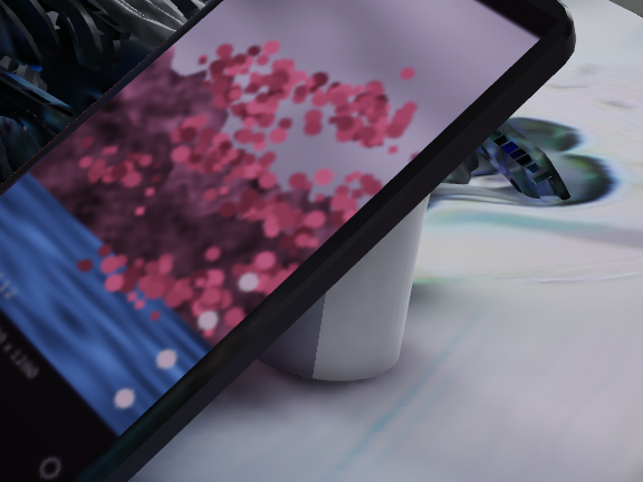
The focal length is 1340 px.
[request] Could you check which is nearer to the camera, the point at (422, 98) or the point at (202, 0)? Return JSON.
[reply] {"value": "point at (422, 98)"}
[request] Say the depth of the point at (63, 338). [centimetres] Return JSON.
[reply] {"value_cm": 26.9}
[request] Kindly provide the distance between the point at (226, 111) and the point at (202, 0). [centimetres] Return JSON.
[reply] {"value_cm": 41.9}
